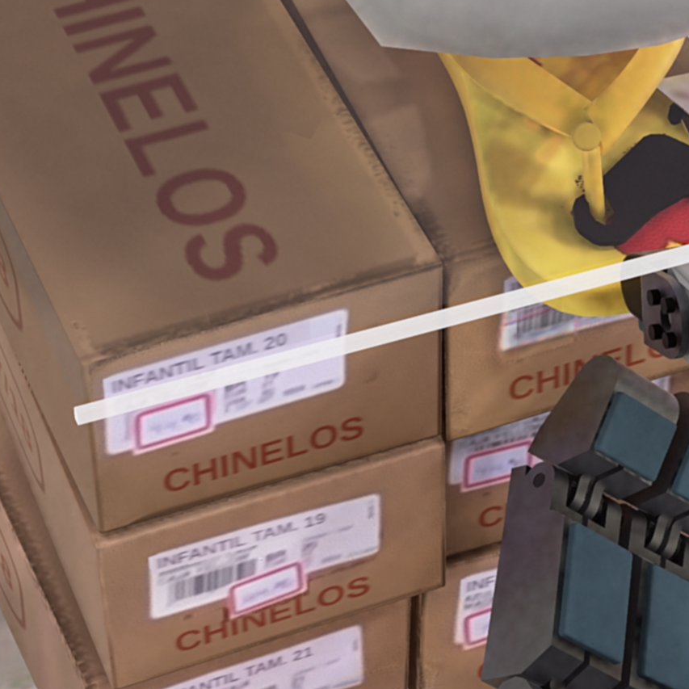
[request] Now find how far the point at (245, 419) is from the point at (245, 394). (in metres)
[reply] I'd say 0.009 m.
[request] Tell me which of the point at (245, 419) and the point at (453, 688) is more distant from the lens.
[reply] Probably the point at (453, 688).
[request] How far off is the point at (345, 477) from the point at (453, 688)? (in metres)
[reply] Approximately 0.123 m.
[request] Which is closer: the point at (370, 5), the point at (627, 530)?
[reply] The point at (370, 5) is in front.
